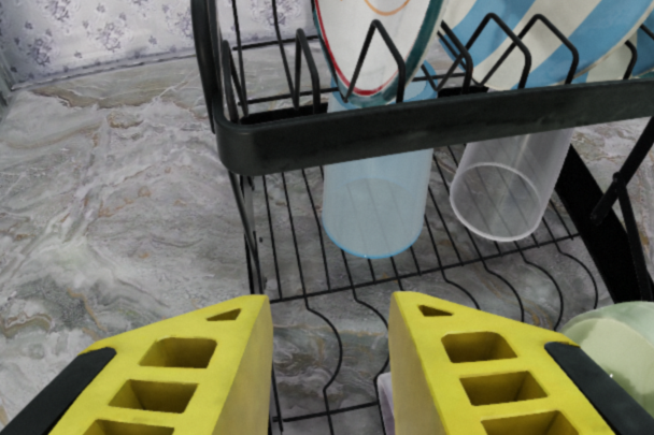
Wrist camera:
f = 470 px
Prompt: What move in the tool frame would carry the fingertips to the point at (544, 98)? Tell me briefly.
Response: It's 7 centimetres right, 3 centimetres up and 6 centimetres forward.

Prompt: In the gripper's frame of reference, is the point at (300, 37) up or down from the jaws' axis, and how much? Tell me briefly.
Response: Move 4 centimetres up.

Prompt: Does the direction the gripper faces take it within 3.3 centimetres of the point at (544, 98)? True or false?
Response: false

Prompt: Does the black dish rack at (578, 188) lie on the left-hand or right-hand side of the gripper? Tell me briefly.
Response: The answer is right.

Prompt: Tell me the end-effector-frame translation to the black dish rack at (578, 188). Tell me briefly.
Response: Go 22 centimetres right, 11 centimetres down and 24 centimetres forward.

